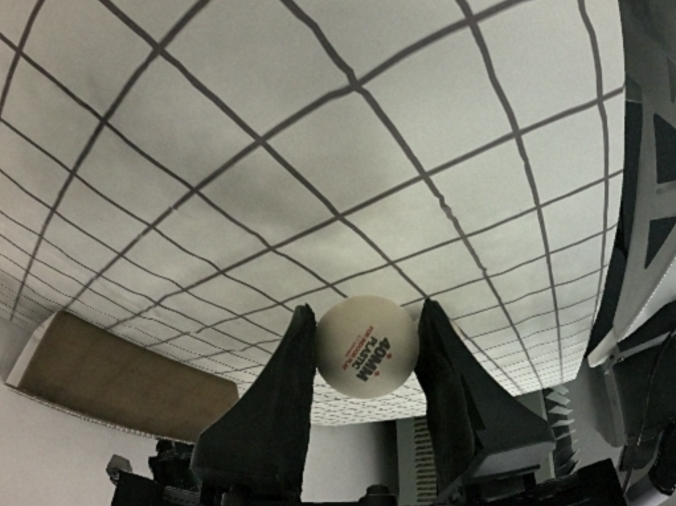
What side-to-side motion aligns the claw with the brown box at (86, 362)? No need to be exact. 24 cm to the left
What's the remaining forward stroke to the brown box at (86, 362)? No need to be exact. About 4 cm
